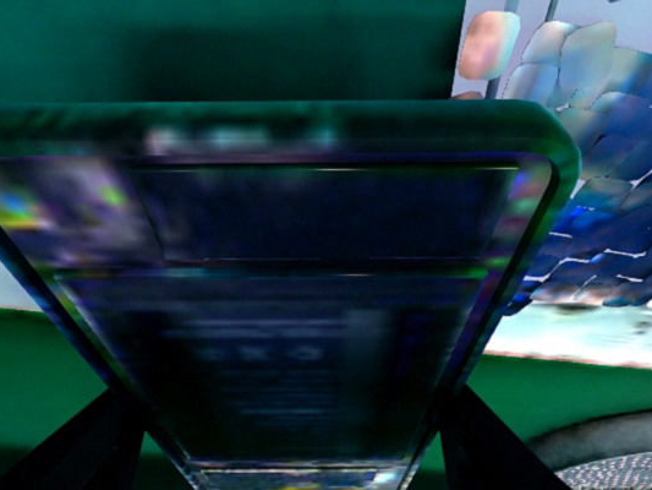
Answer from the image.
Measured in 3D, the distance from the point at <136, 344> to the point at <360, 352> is 3.9 cm.
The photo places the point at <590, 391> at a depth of 18.0 cm.
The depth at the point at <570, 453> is 20.0 cm.
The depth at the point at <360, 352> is 7.6 cm.
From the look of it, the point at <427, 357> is 7.7 cm from the camera.
